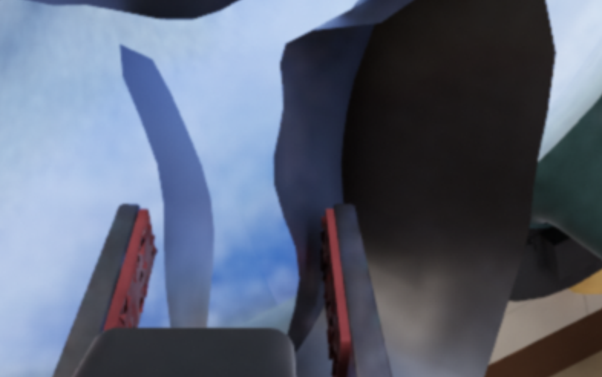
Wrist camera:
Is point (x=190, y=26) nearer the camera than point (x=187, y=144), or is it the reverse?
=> Point (x=187, y=144).
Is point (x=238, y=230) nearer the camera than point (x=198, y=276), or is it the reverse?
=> Point (x=198, y=276).
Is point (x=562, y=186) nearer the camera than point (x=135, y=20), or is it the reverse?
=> Point (x=135, y=20).
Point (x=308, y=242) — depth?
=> Approx. 15.2 centimetres.
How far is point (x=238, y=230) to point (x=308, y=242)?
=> Approx. 11.8 centimetres.
